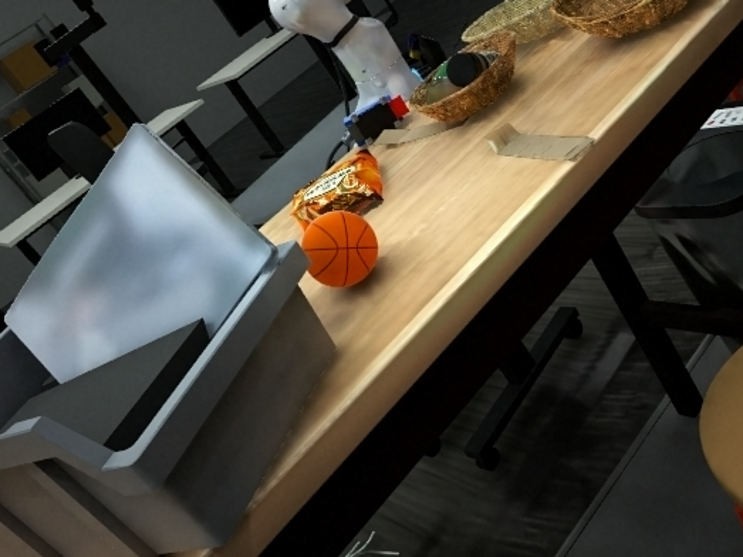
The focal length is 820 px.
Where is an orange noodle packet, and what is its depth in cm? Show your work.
Location: (350, 193)
Edge pixels: (289, 214), (379, 172)
Span in the image = sqrt((379 - 289)**2 + (214 - 172)**2) = 99 px
Real span ~ 14.0 cm
Depth = focal length * real span / span in the image = 820 * 14.0 / 99 = 116.0 cm
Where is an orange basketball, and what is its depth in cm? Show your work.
Location: (327, 240)
Edge pixels: (339, 210), (339, 286)
Span in the image = 286 - 210 = 76 px
Real span ~ 8.5 cm
Depth = focal length * real span / span in the image = 820 * 8.5 / 76 = 91.7 cm
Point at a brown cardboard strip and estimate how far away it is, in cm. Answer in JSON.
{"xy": [434, 128], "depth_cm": 126.1}
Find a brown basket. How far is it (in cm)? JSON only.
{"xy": [635, 7], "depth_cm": 106.3}
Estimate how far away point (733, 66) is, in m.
1.09
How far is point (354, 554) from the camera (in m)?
2.05
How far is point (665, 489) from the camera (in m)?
1.77
